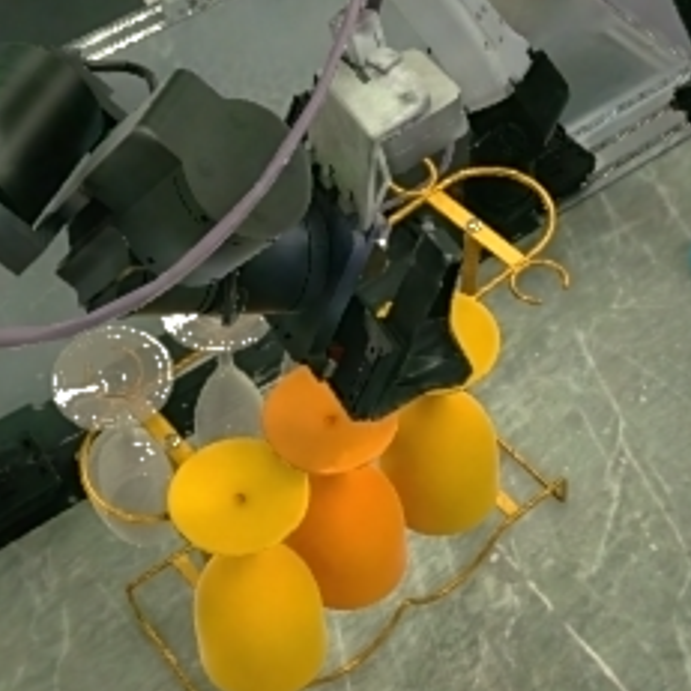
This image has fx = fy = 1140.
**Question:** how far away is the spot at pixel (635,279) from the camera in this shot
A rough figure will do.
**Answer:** Approx. 43 inches.

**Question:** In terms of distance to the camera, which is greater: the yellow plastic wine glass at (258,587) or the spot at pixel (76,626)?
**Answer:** The spot at pixel (76,626).

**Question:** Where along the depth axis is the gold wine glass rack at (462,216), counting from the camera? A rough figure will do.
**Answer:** Approx. 28 inches.

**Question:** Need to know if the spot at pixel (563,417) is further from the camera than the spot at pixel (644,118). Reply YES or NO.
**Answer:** NO.

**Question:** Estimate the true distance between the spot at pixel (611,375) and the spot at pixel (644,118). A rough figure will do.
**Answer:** Approx. 13 inches.

